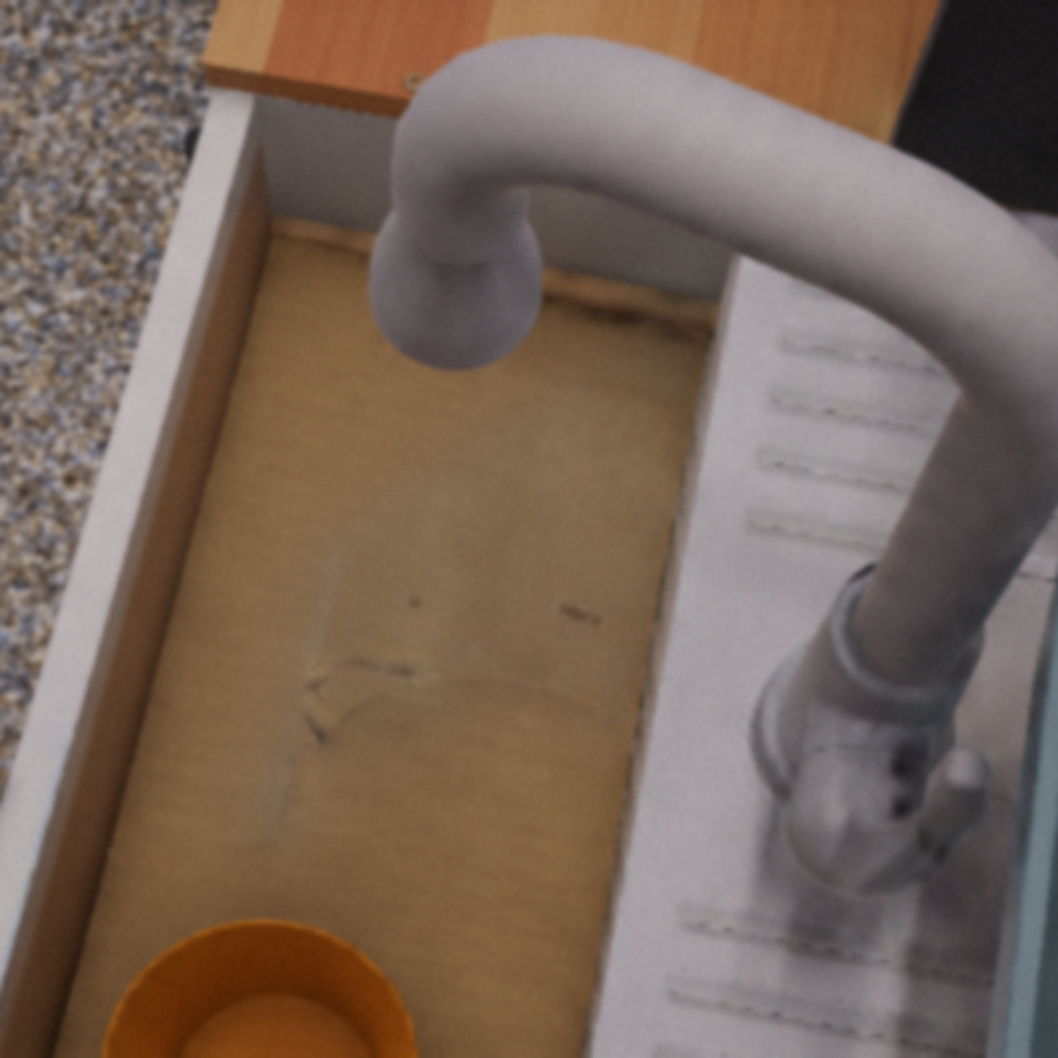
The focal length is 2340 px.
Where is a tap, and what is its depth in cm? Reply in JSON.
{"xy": [882, 821], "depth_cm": 52.4}
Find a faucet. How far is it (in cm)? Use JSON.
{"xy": [940, 268], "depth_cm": 37.2}
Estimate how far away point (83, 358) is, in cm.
122.8
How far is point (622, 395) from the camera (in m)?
0.743
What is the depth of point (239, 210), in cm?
69.3
